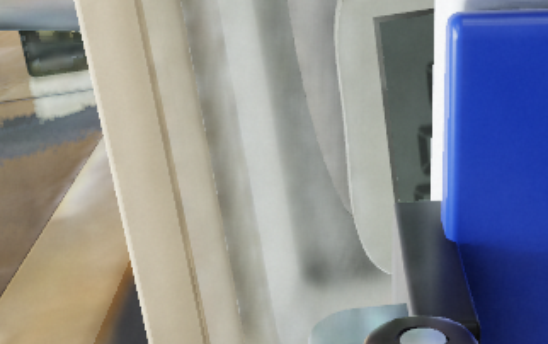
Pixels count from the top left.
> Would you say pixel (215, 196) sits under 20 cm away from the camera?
nope
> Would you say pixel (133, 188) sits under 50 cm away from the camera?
yep
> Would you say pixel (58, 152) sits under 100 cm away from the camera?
yep
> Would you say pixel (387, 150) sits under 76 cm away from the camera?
yep
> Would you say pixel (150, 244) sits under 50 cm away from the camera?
yep
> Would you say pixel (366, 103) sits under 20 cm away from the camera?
nope
